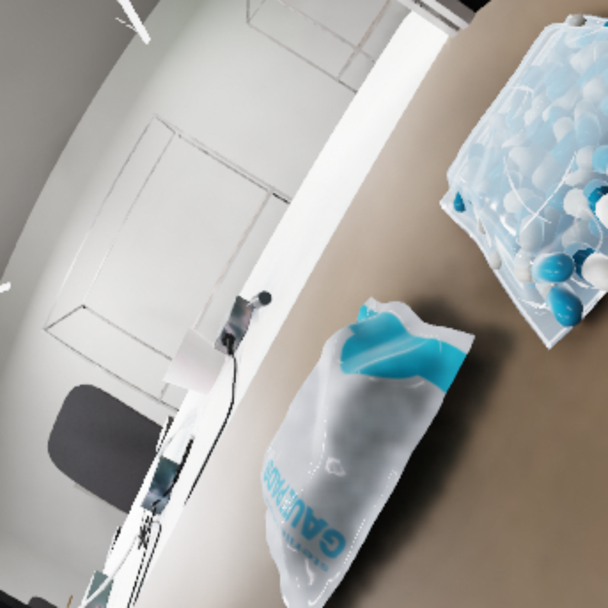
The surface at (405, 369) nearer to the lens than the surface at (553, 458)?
no

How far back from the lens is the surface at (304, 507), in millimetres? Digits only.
150

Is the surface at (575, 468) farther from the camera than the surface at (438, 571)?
no

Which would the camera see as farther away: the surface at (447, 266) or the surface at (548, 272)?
surface at (447, 266)

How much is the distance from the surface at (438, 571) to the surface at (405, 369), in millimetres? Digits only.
58

